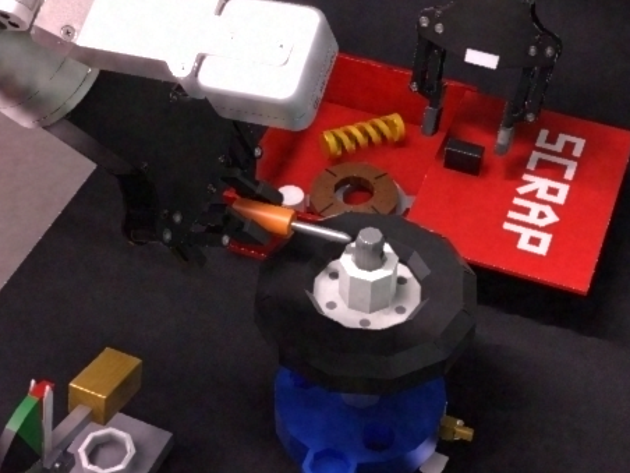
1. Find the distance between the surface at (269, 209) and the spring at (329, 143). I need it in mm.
235 mm
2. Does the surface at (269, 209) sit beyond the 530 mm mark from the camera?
Yes
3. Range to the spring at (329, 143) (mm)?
889 mm
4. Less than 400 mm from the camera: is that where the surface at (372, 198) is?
No
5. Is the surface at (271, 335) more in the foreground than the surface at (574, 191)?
Yes
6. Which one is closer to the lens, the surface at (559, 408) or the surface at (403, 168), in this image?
The surface at (559, 408)
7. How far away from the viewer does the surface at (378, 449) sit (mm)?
734 mm
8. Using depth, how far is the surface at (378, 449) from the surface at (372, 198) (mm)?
187 mm
